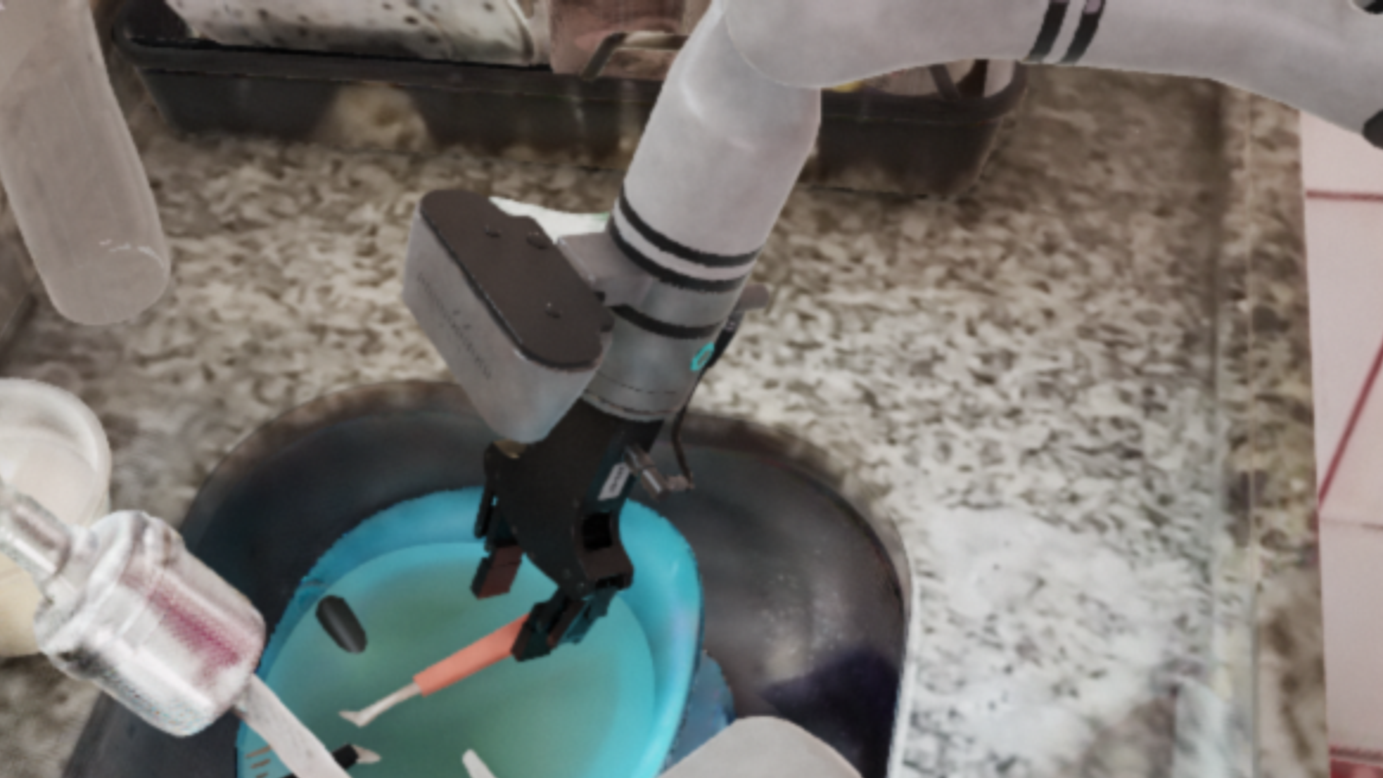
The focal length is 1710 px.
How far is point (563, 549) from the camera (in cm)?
71.7
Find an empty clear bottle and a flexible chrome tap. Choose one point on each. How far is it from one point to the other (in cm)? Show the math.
Empty clear bottle: at (48, 134), depth ≈ 75.1 cm
Flexible chrome tap: at (150, 591), depth ≈ 42.8 cm
Offset in the image plane ≈ 21.4 cm
Depth offset = 75.1 − 42.8 = 32.3 cm
Distance = √(offset in the image plane² + depth offset²) = √(21.4² + 32.3²) = 38.7 cm
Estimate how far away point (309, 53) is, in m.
0.862
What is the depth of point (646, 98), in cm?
81.4
